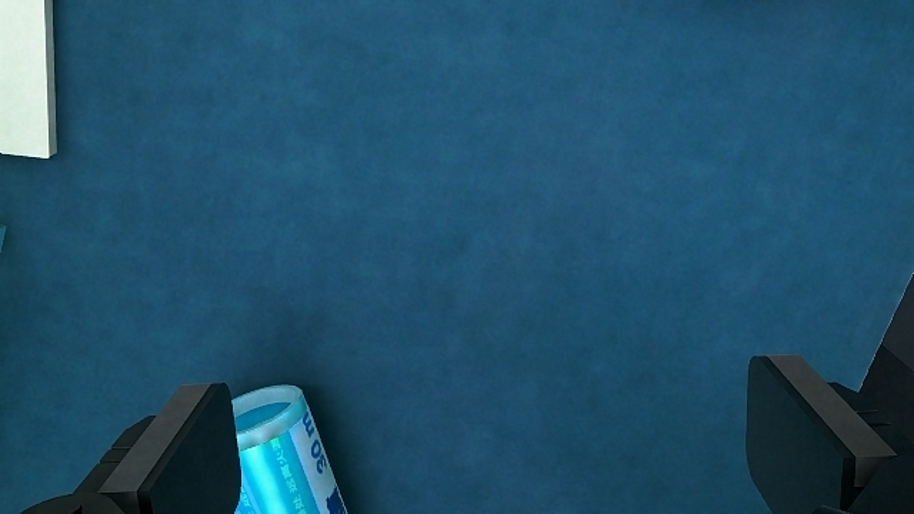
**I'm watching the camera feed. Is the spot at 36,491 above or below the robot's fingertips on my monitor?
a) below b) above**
a

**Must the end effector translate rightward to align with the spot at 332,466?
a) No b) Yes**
a

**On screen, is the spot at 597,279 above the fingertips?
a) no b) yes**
b

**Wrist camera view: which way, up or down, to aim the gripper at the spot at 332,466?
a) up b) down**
b

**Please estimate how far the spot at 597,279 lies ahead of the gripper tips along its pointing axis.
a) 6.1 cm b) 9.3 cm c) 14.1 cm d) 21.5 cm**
d

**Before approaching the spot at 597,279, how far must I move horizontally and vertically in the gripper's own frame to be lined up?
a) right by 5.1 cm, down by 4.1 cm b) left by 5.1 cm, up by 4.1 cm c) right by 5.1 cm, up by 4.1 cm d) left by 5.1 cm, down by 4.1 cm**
a

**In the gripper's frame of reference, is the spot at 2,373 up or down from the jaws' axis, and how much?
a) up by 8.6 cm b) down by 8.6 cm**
b

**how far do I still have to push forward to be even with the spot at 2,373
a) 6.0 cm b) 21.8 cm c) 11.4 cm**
b

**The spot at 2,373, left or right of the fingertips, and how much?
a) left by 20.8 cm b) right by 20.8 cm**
a

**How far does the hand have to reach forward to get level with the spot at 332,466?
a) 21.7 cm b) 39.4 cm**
a

